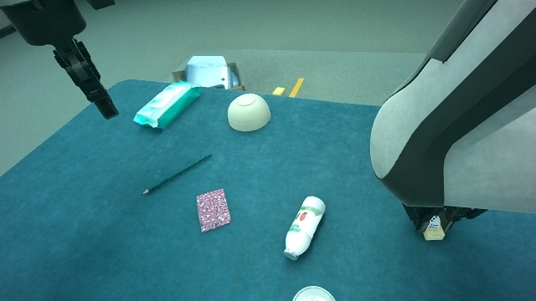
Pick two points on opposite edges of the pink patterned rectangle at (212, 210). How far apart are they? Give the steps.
True span ≈ 5.7 cm
Edges: (198, 214), (227, 206)
Span in the image = √((227 - 198)² + (214 - 206)²) = 30 px
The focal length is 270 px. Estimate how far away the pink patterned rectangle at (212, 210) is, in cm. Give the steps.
Distance = focal length × true span / span in the image = 270 × 5.7 / 30 = 51.3 cm
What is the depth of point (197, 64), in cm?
169.8
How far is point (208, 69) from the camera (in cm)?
162.2
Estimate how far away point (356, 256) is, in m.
0.43
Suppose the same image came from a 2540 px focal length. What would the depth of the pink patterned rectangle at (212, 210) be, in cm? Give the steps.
Distance = focal length × true span / span in the image = 2540 × 5.7 / 30 = 482.6 cm
